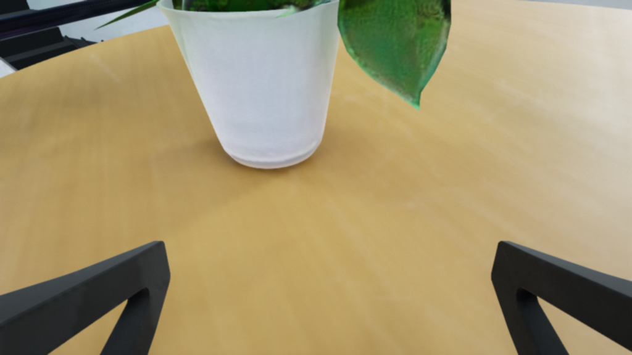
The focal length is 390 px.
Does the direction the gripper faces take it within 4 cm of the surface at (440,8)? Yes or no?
no
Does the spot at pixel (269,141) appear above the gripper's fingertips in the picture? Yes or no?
yes
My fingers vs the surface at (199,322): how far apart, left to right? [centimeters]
left: 5.6
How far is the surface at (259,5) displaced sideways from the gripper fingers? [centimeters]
left: 3.3
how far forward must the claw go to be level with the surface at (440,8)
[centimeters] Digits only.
11.6
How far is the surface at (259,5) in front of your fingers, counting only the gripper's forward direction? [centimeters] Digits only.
11.7
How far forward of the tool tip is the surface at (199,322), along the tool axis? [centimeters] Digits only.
3.1
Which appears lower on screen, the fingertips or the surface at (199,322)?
the surface at (199,322)
